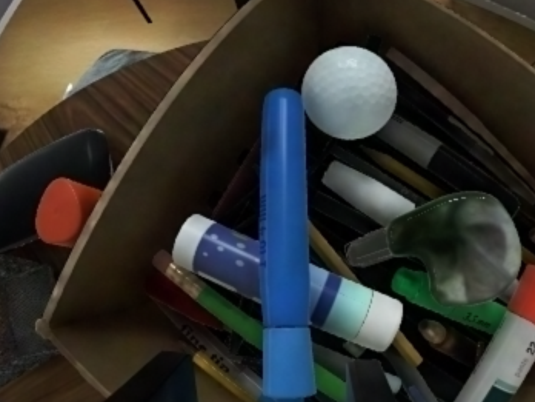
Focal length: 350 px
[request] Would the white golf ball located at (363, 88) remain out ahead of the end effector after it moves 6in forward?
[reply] no
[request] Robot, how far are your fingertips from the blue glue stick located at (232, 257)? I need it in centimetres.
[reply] My estimate: 6.9cm.
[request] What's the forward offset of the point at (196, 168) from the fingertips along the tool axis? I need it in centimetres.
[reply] Around 9.4cm forward.
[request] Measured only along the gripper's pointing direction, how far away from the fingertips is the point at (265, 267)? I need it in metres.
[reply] About 0.045m.
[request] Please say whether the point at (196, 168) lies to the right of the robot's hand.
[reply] no
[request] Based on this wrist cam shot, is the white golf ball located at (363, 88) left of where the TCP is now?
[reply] no
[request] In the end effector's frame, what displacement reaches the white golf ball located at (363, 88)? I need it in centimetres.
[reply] It's 2.8cm right, 9.0cm up and 6.1cm forward.
